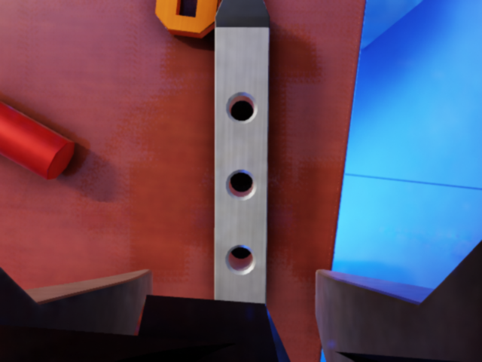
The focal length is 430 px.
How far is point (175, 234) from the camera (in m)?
0.128
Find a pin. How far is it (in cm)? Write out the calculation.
Location: (44, 159)
Endpoints: (17, 163), (39, 122)
Size in the image = √((39 − 17)² + (163 − 122)²) = 47 px
Physical size ≈ 1.3 cm
Depth = focal length × physical size ÷ size in the image = 430 × 1.3 ÷ 47 = 11.9 cm
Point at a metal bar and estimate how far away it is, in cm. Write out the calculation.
Location: (235, 142)
Endpoints: (214, 153), (267, 153)
Size in the image = 267 − 214 = 53 px
Physical size ≈ 1.4 cm
Depth = focal length × physical size ÷ size in the image = 430 × 1.4 ÷ 53 = 11.4 cm
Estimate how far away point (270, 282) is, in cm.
12.9
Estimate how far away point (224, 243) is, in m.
0.114
